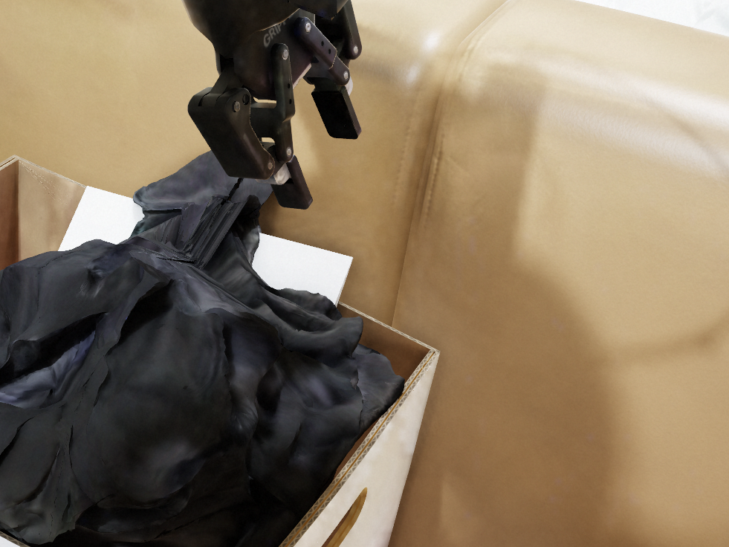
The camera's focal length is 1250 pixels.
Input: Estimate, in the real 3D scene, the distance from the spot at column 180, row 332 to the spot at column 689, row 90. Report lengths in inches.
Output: That's roughly 15.0 in.
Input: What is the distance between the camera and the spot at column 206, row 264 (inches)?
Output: Depth: 36.7 in.
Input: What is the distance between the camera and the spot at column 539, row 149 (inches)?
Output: Close to 34.7 in.
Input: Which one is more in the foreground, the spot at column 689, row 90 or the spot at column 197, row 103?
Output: The closer one is the spot at column 197, row 103.
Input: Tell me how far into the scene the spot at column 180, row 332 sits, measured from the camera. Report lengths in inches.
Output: Its depth is about 30.6 in.
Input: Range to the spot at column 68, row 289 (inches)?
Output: 31.6 in, roughly.
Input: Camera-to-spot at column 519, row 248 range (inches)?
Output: It's about 35.3 in away.
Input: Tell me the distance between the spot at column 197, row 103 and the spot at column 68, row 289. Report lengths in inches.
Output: roughly 7.5 in
